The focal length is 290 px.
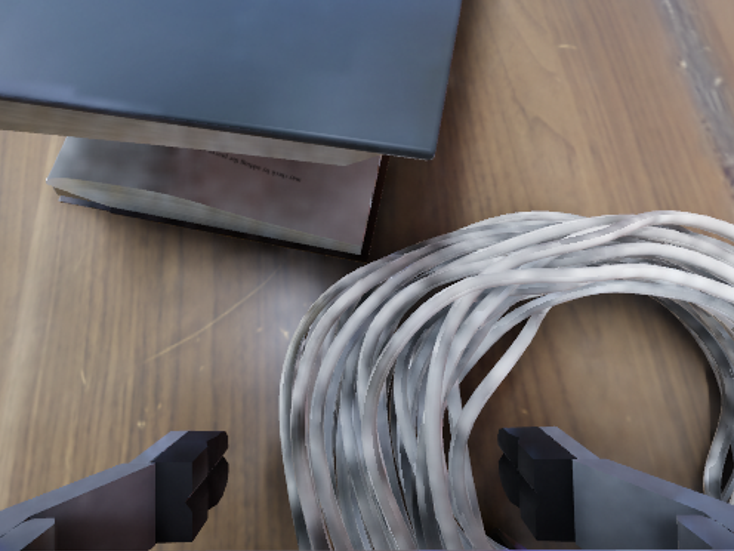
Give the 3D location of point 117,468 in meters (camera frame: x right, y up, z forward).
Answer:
(-0.054, -0.042, 0.061)

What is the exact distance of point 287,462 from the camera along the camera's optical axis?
0.091 metres

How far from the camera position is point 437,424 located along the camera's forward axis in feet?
0.251

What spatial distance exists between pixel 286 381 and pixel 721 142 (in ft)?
0.771

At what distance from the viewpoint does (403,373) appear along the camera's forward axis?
88mm

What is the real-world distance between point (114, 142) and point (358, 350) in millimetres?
128

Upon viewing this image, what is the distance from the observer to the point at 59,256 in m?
0.141

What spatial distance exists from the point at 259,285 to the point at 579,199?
16.1cm

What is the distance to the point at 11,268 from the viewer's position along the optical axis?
5.52 inches

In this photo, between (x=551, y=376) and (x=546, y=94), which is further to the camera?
(x=546, y=94)

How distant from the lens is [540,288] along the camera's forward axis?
0.090 m

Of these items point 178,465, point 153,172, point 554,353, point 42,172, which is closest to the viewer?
point 178,465

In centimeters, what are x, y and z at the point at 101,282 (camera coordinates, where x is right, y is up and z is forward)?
(-13.1, -0.3, 13.8)

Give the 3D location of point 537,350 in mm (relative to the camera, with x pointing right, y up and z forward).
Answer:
(75, -33, 131)

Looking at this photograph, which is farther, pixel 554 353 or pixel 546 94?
pixel 546 94

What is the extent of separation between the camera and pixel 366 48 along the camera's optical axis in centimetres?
5.7

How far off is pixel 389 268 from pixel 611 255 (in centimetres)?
6.9

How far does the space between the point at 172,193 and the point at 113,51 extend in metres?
0.056

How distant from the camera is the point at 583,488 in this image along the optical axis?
6.3cm

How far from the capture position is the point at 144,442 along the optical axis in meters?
0.124

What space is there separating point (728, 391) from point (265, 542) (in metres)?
0.194

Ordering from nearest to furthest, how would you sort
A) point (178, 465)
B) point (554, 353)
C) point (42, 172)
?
point (178, 465), point (554, 353), point (42, 172)
